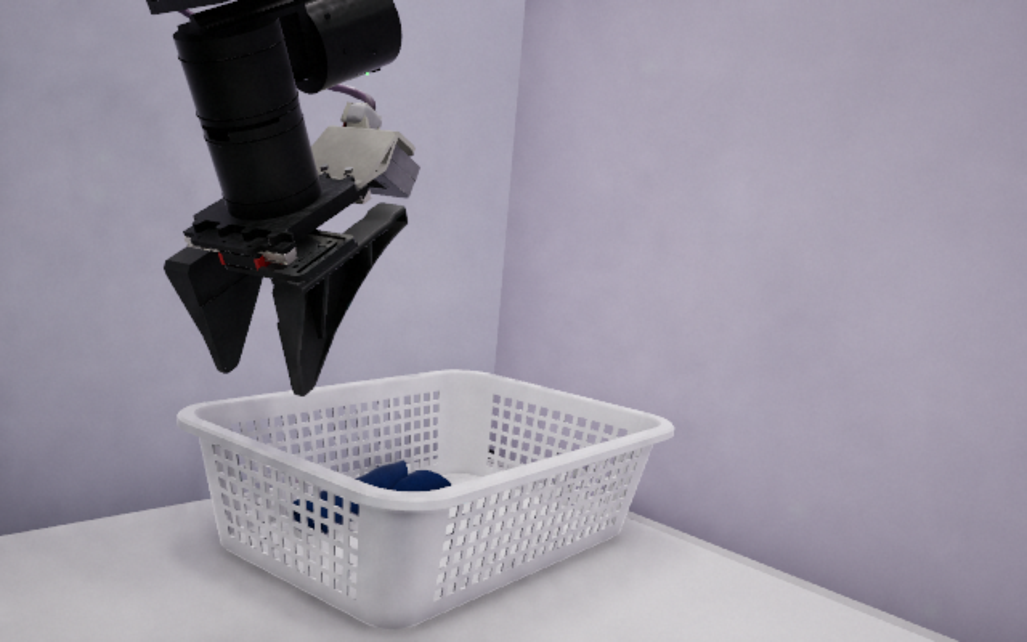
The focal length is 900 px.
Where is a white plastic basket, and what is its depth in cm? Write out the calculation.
Position in the image: (458, 554)
Endpoints: (217, 527), (643, 469)
Span in the image = sqrt((643 - 217)^2 + (527 - 469)^2) = 430 px
Physical span ≈ 36.8 cm
Depth = focal length * physical span / span in the image = 900 * 36.8 / 430 = 77.0 cm
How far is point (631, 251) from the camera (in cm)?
90.4
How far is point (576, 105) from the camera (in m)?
0.952
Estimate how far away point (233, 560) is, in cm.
67.4
